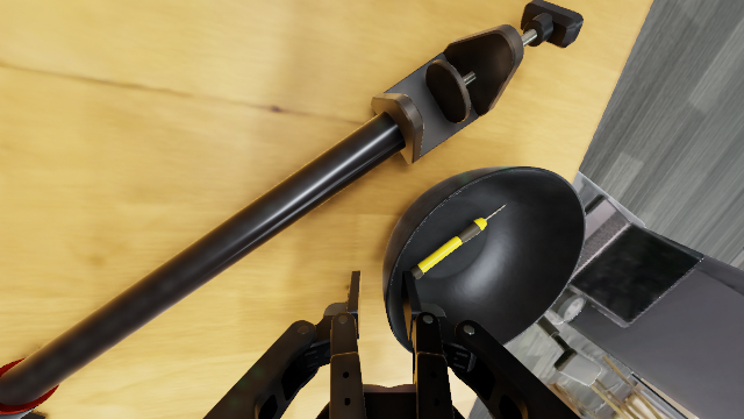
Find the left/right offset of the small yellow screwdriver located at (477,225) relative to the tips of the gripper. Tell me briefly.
Best guess: 90 millimetres right.
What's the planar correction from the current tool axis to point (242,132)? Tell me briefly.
Move the gripper 95 millimetres left and 97 millimetres up.
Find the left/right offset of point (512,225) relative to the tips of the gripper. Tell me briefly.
Best guess: 131 millimetres right.
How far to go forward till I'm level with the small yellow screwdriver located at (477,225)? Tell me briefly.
61 millimetres or so.
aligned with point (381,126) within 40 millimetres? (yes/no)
no
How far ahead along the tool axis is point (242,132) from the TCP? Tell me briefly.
Still 36 millimetres.
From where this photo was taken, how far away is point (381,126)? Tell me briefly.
The camera is 143 millimetres from point (381,126).
